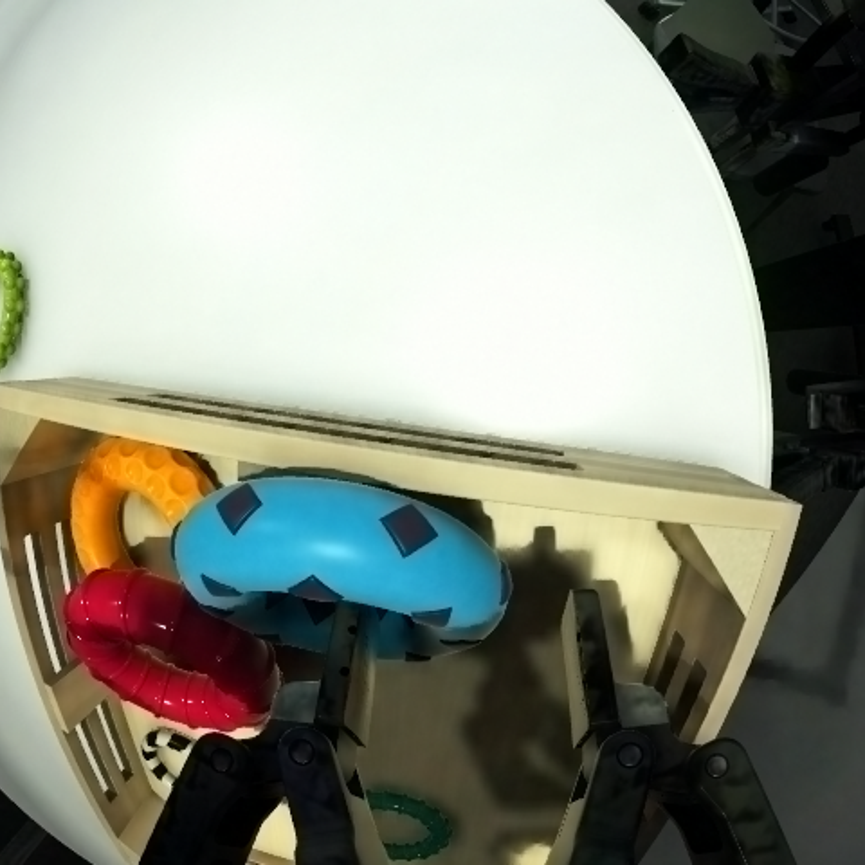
How far is the small lime-green ring at <11, 282> displaced sideways from the gripper fingers? Answer: 22.7 cm left.
distance gripper fingertips→the spot at <617, 485>? Answer: About 4.9 cm.
Left/right offset of the spot at <646, 350> with respect to the end effector? Answer: 6.2 cm right.
